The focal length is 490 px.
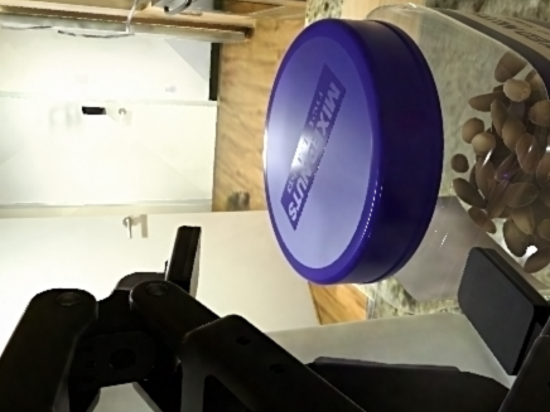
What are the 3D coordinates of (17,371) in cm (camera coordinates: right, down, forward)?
(-4.5, 2.9, 8.2)

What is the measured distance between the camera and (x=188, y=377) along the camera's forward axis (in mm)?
96

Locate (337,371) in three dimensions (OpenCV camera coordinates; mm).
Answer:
(12, 32, 97)

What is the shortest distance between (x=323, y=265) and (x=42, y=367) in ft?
0.444

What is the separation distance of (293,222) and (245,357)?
0.481 feet

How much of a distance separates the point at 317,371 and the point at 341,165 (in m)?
0.106

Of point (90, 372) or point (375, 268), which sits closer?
point (90, 372)

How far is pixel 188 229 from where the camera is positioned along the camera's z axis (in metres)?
0.148

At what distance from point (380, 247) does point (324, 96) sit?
0.212 feet

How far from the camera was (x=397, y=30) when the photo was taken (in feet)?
0.618

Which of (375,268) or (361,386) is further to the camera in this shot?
(375,268)

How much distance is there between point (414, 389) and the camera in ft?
0.308

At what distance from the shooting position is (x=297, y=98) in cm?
22.4

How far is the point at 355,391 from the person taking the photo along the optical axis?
3.61 inches

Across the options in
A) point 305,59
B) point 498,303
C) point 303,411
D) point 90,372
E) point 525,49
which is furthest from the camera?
point 305,59

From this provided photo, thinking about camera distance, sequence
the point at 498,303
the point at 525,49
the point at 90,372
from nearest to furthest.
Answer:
the point at 90,372, the point at 498,303, the point at 525,49

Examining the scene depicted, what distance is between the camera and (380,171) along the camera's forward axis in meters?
0.166

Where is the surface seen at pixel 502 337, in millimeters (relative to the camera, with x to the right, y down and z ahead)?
(62, 36, 140)

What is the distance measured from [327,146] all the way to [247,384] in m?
0.131

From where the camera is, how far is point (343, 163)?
18.8 centimetres

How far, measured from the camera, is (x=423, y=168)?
6.72 inches

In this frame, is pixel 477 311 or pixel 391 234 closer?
pixel 477 311

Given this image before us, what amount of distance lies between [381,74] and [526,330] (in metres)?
0.090
